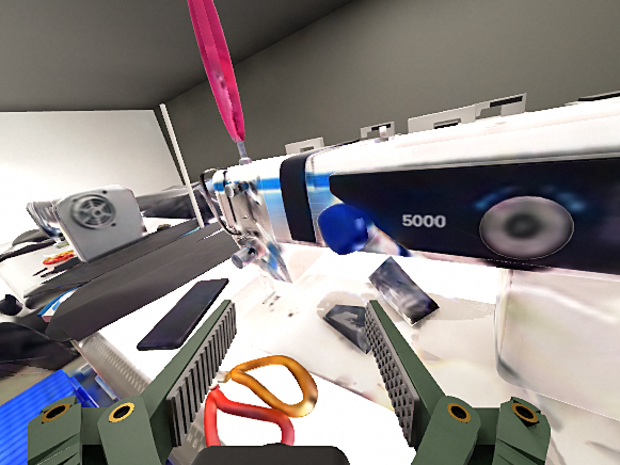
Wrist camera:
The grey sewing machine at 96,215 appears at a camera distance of 709 mm.
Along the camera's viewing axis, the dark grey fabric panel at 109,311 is 452 mm out.
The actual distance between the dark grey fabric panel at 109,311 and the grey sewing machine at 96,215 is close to 430 mm.
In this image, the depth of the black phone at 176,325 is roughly 374 mm.
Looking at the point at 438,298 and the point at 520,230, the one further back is the point at 438,298.
